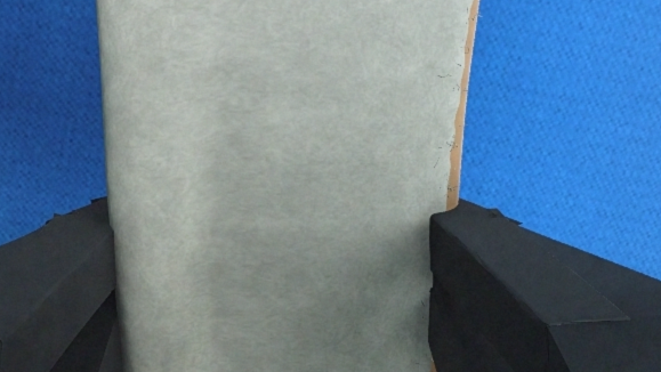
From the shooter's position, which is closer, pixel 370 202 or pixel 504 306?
pixel 504 306

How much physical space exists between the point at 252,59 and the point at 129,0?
0.020m

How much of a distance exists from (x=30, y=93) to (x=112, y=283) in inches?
3.64

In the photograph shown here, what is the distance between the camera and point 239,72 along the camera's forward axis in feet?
0.432

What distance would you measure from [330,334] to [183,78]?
0.052 meters

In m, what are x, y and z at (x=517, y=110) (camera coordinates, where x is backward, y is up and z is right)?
(-0.219, 0.019, 0.048)

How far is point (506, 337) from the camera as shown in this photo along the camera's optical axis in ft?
0.361

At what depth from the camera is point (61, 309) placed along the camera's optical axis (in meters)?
0.112

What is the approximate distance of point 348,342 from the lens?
150mm

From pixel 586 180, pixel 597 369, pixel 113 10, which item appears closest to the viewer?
pixel 597 369

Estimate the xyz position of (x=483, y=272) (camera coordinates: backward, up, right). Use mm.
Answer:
(-118, -12, 21)

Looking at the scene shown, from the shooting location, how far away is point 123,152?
0.132 m

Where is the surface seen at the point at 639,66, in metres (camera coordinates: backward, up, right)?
(-0.216, 0.030, 0.077)

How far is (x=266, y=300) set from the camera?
0.476 feet

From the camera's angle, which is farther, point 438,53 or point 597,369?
point 438,53

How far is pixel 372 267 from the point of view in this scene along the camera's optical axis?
0.477 feet

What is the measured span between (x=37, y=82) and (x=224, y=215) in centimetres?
9.5

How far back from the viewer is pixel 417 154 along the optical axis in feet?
0.459

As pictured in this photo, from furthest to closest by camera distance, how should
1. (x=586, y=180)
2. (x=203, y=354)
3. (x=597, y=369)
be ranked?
(x=586, y=180)
(x=203, y=354)
(x=597, y=369)

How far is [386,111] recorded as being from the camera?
0.447 ft
